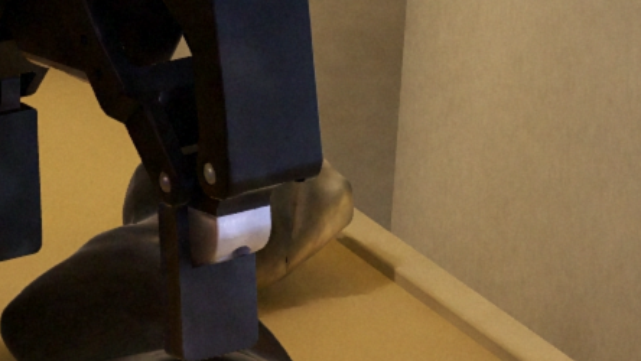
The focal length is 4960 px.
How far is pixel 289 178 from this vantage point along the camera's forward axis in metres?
1.134

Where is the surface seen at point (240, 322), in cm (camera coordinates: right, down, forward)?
(-1.9, 3.3, 116.6)

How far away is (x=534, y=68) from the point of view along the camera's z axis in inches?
74.87

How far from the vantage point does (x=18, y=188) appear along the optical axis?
123.4cm

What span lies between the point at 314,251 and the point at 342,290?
0.023 meters

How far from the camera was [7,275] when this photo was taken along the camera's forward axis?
165.9 cm

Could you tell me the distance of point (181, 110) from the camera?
3.788 ft

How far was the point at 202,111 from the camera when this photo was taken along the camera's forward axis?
1.126 m

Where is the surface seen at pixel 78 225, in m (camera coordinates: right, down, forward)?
(-0.085, 0.016, 1.738)

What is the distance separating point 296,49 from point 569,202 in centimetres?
74.0

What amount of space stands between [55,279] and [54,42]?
370 mm

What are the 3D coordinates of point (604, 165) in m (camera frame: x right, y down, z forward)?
(0.104, -0.006, 1.824)

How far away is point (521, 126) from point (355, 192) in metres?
0.173

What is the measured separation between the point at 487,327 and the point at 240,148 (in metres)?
0.495

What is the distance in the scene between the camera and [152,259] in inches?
61.00

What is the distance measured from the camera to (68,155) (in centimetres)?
185.4

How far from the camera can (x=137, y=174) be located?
1.673 meters
